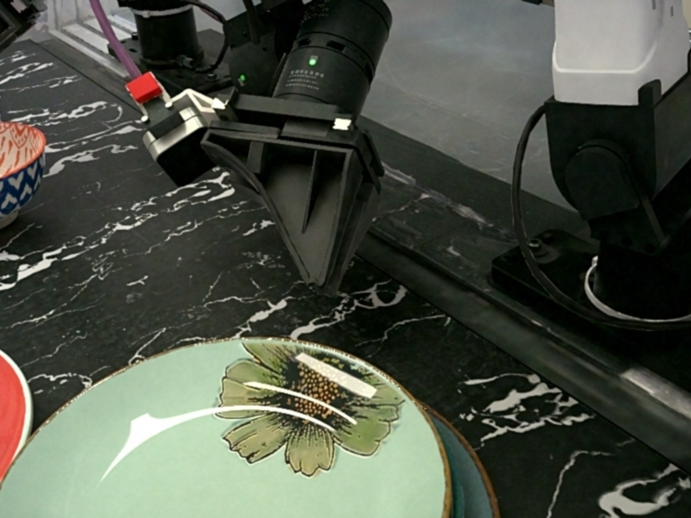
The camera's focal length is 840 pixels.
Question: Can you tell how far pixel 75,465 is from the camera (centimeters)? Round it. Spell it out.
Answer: forty centimetres

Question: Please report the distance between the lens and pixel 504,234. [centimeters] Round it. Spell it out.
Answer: sixty-one centimetres

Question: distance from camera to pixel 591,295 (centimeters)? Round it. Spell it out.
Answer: forty-nine centimetres

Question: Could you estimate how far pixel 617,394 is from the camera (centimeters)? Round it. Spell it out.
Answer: forty-seven centimetres

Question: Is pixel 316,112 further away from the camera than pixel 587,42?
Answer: yes

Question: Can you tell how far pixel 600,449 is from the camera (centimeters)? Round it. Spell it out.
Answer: forty-three centimetres

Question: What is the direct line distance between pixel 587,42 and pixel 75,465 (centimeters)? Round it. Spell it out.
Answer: thirty-two centimetres

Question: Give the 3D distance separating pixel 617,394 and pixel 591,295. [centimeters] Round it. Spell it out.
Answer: six centimetres

